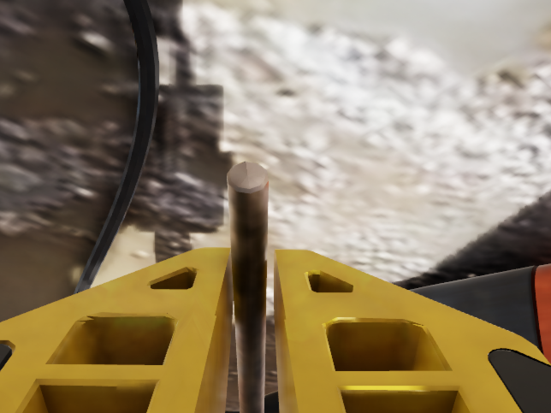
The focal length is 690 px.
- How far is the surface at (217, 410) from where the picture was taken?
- 8cm.
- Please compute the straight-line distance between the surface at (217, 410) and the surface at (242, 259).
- 2cm.
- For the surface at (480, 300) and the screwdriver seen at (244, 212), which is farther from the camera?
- The surface at (480, 300).
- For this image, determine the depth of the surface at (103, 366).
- 7cm.
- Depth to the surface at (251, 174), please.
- 8cm.
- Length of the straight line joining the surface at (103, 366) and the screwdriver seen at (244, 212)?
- 2cm.
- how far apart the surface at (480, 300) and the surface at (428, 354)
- 22cm.
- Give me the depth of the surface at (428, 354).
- 7cm.
